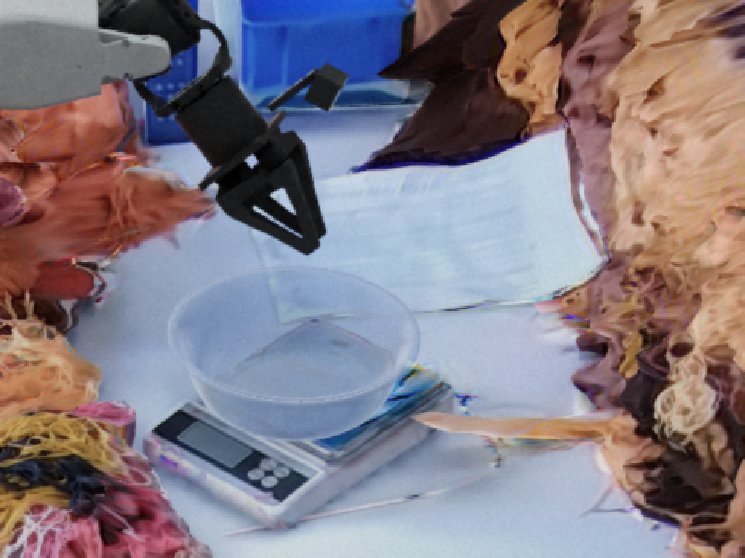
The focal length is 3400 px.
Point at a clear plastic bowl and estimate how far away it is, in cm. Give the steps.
Pixel: (311, 388)
Edges: (172, 352), (418, 352)
Size in the image = 418 - 172 = 246 px
Physical size ≈ 19.5 cm
Depth = focal length · physical size / size in the image = 3400 · 19.5 / 246 = 269.5 cm
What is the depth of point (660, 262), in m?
2.867
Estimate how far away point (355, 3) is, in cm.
319.1
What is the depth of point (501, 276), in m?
2.967
